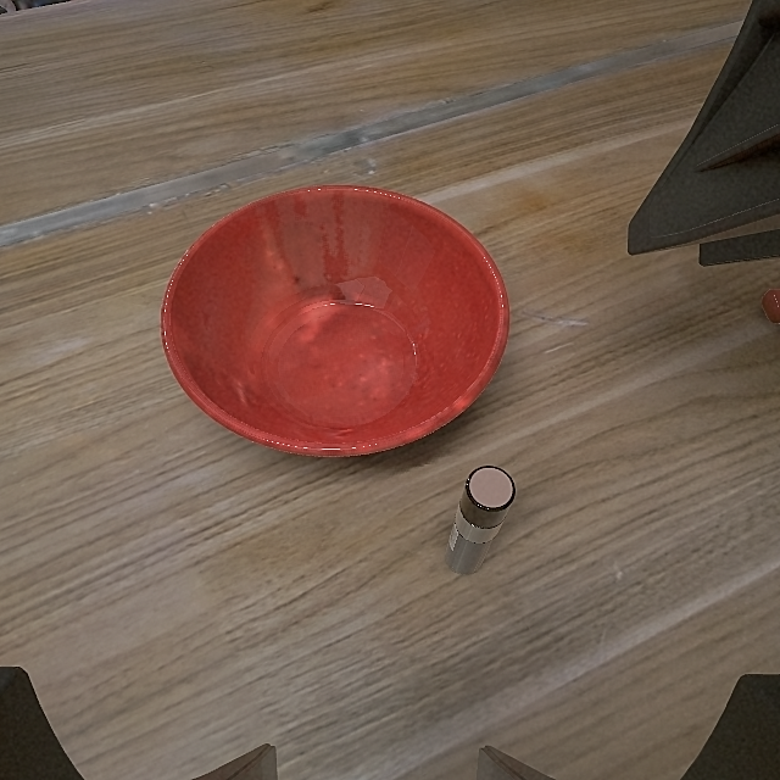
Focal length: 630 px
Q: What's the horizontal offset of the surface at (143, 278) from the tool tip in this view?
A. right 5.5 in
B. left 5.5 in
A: B
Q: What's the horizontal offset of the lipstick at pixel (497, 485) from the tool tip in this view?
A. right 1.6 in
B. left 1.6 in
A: A
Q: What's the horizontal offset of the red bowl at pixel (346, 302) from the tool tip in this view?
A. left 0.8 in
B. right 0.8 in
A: A
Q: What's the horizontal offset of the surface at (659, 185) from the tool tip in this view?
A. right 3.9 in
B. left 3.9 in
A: A
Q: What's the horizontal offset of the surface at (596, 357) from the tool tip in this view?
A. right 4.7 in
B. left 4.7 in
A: A
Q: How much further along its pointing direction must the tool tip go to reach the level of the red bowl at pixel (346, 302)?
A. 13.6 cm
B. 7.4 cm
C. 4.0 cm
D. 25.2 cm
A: D
